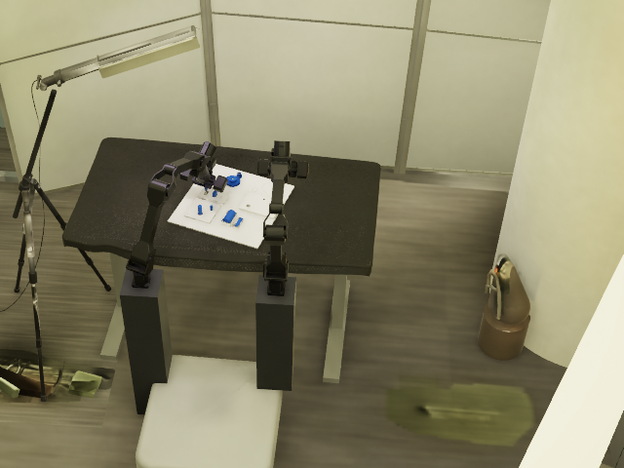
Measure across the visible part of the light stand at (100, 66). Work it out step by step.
True span ≈ 60.8 cm
Edges: (36, 87), (195, 36)
Apparent span = sqrt((195 - 36)^2 + (87 - 36)^2) = 167 px
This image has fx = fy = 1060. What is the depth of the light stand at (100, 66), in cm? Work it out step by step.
Depth = focal length * true span / apparent span = 1060 * 60.8 / 167 = 385.9 cm
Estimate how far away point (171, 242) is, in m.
4.063
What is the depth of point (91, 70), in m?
3.715
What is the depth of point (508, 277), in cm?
446.2
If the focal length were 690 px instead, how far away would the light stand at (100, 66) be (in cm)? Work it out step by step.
Depth = focal length * true span / apparent span = 690 * 60.8 / 167 = 251.2 cm
